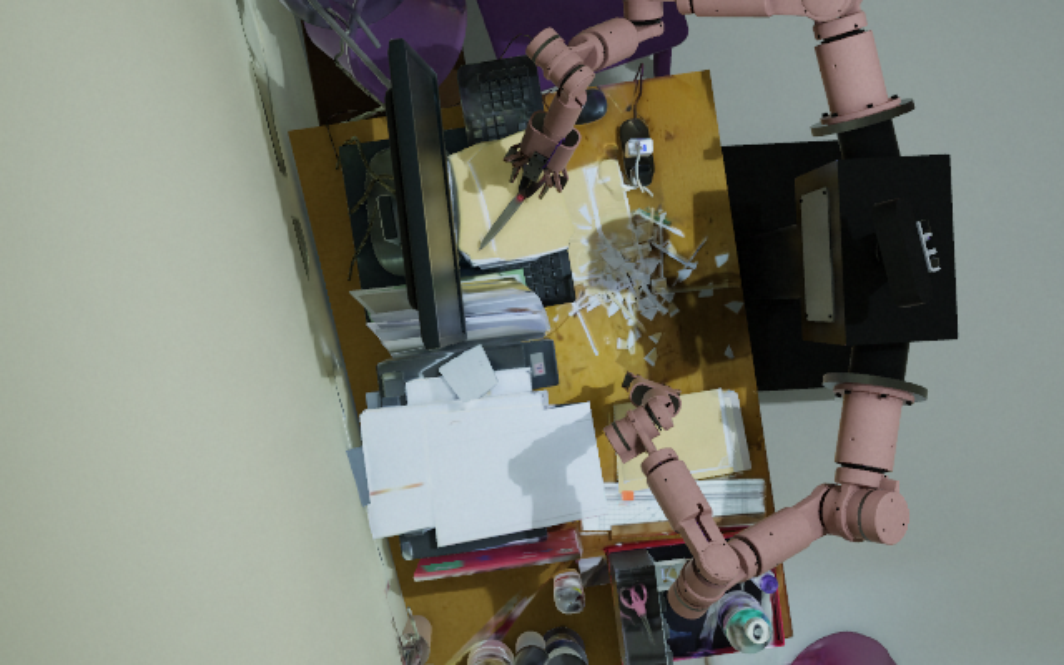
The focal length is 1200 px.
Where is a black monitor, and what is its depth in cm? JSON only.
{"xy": [421, 132], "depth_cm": 189.8}
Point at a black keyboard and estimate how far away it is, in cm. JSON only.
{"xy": [504, 100], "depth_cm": 220.6}
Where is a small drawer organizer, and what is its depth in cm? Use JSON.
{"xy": [639, 637], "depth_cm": 217.9}
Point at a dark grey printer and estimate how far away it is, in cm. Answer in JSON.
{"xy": [388, 378], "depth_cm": 216.0}
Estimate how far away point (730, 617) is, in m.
2.242
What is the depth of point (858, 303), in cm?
187.4
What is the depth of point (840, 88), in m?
1.920
